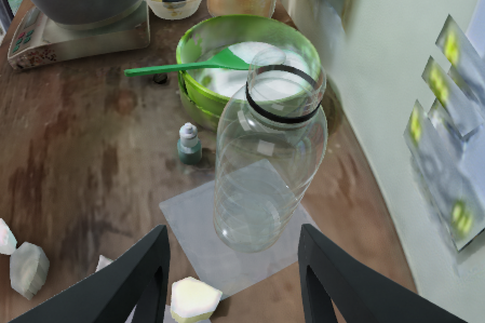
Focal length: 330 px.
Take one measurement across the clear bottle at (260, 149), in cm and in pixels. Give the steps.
Physical size ≈ 6.0 cm
Endpoints: (216, 147), (324, 152)
Size in the image = √((324 - 216)² + (152 - 147)²) = 108 px
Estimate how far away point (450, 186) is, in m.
0.199
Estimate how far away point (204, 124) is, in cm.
35.7
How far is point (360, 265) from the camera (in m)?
0.073
